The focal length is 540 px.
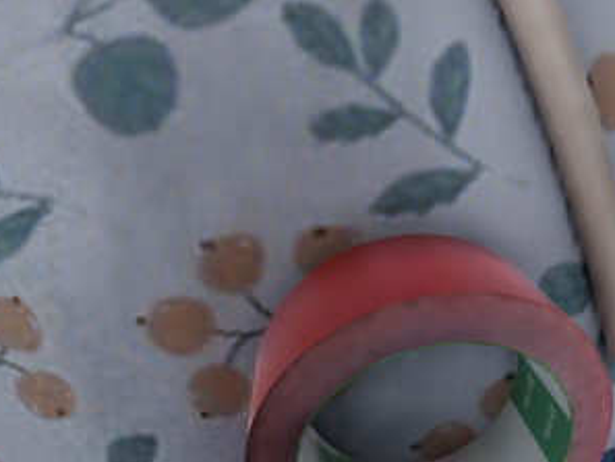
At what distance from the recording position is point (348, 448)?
0.596ft

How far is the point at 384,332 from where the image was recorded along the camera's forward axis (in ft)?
0.391

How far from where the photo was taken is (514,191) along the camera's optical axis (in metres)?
0.157

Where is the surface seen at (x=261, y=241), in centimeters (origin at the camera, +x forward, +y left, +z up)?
(16.0, 1.3, -0.3)

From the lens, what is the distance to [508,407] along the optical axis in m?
0.176

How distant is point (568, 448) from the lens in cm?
13.3

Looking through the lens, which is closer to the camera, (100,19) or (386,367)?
(100,19)

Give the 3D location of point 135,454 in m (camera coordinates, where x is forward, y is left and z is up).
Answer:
(0.183, 0.063, -0.083)

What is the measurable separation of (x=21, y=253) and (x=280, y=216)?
86 millimetres

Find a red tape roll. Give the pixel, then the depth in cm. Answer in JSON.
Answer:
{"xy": [408, 284], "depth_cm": 12.5}

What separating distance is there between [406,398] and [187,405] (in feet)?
0.243

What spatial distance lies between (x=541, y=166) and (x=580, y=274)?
0.133ft

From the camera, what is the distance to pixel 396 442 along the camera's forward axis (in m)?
0.181

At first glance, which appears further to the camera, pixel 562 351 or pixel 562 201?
pixel 562 201

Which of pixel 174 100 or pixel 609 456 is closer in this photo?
pixel 174 100

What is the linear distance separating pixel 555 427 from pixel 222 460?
0.373 ft

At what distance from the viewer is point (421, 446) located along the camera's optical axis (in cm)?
18.2

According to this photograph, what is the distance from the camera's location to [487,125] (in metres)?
0.151
